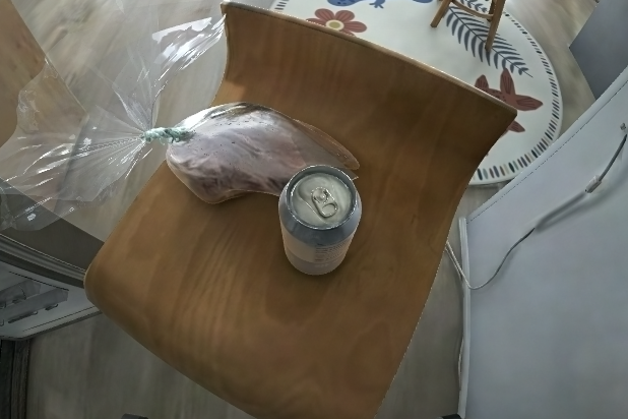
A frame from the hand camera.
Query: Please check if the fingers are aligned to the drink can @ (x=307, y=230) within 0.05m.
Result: yep
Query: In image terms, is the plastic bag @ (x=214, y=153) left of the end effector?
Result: yep
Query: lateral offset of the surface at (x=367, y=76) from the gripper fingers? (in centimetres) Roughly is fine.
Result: 8cm right
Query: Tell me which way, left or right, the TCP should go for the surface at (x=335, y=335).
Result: right
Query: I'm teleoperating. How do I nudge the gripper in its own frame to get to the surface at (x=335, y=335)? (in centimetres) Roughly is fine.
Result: 4cm right, then 10cm down, then 20cm forward
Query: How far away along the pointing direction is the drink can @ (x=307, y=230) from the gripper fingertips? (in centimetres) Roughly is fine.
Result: 15cm
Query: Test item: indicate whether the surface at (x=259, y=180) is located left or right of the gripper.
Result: left
